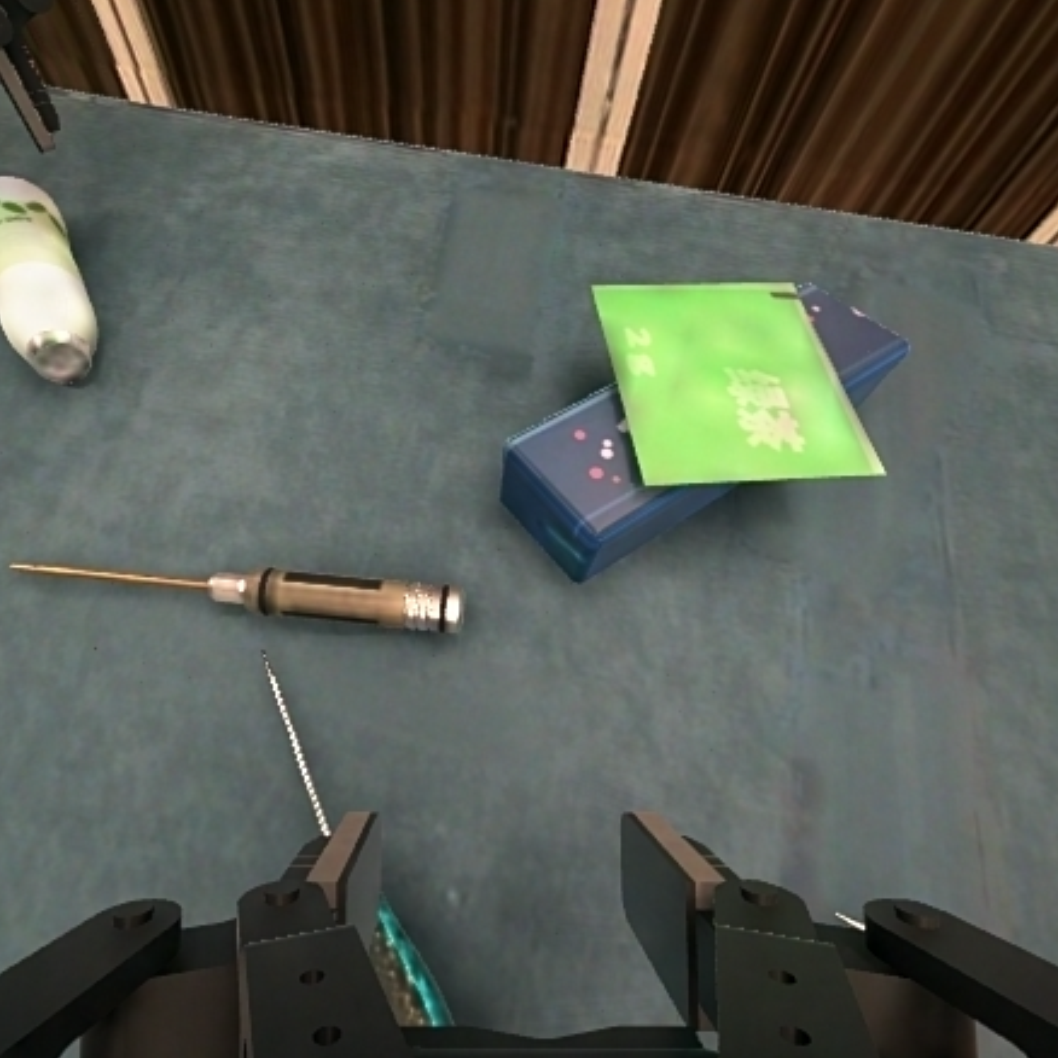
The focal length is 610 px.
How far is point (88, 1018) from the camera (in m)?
0.067
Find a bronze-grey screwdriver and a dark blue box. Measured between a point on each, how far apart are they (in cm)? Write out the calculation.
Bronze-grey screwdriver: pixel (353, 602), depth ~ 21.9 cm
Dark blue box: pixel (527, 510), depth ~ 23.7 cm
Difference across the image ~ 7.3 cm
Depth difference = 23.7 - 21.9 = 1.8 cm
Straight-line distance = sqrt(difference across the image**2 + depth difference**2) = sqrt(7.3**2 + 1.8**2) = 7.5 cm
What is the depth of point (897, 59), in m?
0.548
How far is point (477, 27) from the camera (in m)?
0.580
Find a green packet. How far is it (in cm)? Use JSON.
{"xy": [725, 414], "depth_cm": 21.9}
